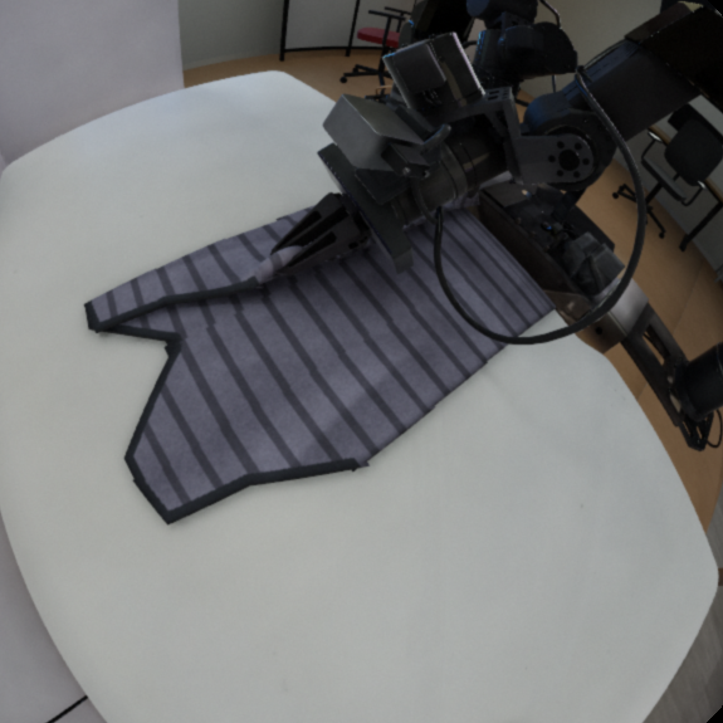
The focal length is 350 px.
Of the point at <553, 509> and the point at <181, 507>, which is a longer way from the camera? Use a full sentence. Of the pair the point at <553, 509> and the point at <181, 507>, the one farther out is the point at <553, 509>.
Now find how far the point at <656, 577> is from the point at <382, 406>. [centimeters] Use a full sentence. Taking depth into account, the point at <382, 406> and the point at <656, 577> are 36.3 centimetres apart.
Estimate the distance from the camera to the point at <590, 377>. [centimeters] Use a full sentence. The z-distance from the camera to the point at <590, 377> is 32.0 centimetres.
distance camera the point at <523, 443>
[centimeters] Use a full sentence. The distance between the lens and the point at <523, 443> is 27.3 centimetres.
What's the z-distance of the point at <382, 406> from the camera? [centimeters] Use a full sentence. By my estimate, the point at <382, 406> is 25.9 centimetres from the camera.
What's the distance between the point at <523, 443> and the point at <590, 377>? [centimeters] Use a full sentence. distance from the point at <523, 443> to the point at <590, 377> is roughly 12.7 centimetres
